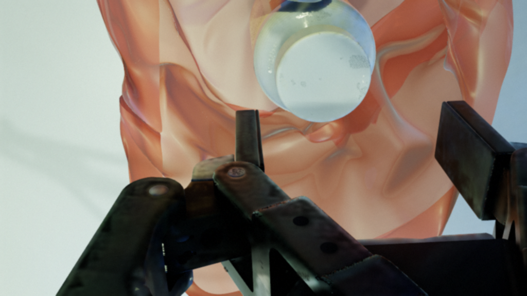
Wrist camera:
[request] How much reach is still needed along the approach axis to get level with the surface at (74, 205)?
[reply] The surface at (74, 205): 14.2 centimetres.
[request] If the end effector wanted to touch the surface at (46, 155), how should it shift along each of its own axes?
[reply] To get to the surface at (46, 155): 15.9 centimetres left, 8.3 centimetres down and 14.2 centimetres forward.
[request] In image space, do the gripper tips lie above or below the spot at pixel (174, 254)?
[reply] In the camera image, the gripper tips are above the spot at pixel (174, 254).
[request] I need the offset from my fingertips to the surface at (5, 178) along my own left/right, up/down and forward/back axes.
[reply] Head 18.8 centimetres left, 9.9 centimetres down and 14.2 centimetres forward.
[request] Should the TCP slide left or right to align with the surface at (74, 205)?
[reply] Pretty sure it's left.
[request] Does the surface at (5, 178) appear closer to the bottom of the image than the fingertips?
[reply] Yes.
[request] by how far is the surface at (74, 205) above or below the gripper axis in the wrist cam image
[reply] A correction of 12.2 centimetres down.
